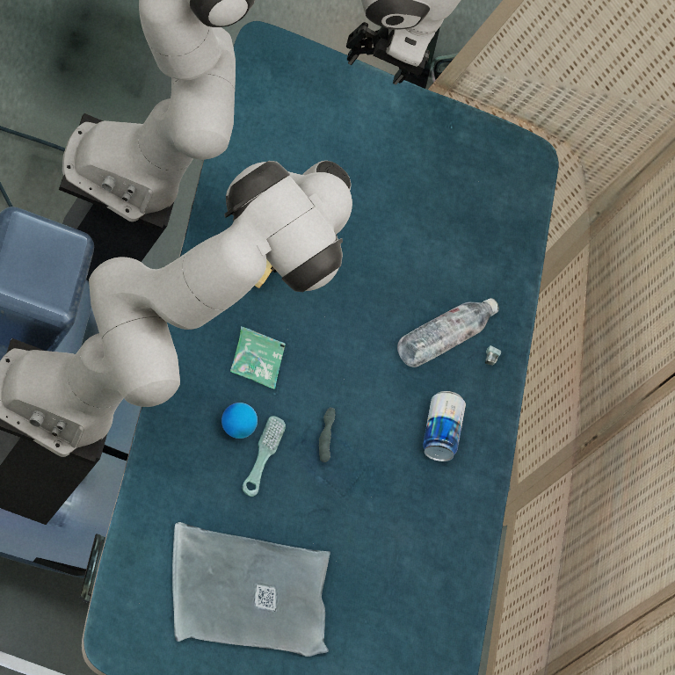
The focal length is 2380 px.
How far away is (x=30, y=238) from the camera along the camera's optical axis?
4263 mm

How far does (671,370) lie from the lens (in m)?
4.656

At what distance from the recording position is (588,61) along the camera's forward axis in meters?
4.902

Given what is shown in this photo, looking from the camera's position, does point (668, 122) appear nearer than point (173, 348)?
No

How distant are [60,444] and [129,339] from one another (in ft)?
1.218

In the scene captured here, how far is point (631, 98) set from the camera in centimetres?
486.0

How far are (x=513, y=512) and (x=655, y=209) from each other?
780 mm

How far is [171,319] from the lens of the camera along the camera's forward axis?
378.0 cm

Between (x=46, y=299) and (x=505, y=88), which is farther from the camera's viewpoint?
(x=505, y=88)

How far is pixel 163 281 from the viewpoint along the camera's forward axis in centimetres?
377.3

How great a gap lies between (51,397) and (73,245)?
357 millimetres

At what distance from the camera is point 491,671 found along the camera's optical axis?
16.433ft

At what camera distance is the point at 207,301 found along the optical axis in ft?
12.261

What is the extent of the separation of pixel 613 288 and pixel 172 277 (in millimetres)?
1470

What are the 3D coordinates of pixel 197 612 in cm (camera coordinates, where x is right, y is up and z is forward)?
(-24.1, -47.2, 408.7)

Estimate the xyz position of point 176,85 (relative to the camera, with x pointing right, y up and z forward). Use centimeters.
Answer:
(-27.9, 43.6, 412.0)

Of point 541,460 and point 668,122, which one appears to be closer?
point 668,122
